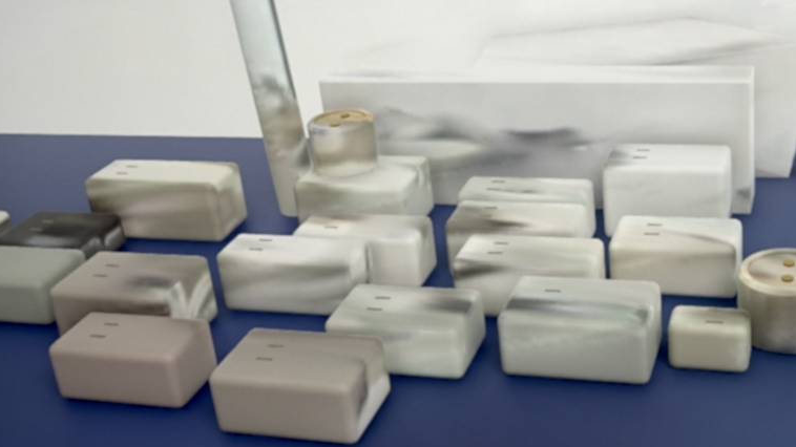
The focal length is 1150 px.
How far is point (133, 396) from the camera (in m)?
0.479
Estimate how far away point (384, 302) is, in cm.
49.7
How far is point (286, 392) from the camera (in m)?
0.440
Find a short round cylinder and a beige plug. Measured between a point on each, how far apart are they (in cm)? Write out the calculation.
Short round cylinder: pixel (348, 146), depth ≈ 60.8 cm
Beige plug: pixel (118, 352), depth ≈ 47.4 cm
Gap across the image ≈ 11.7 cm
Depth gap = 60.8 - 47.4 = 13.4 cm
Straight-line distance = √(gap across the image² + depth gap²) = √(11.7² + 13.4²) = 17.8 cm
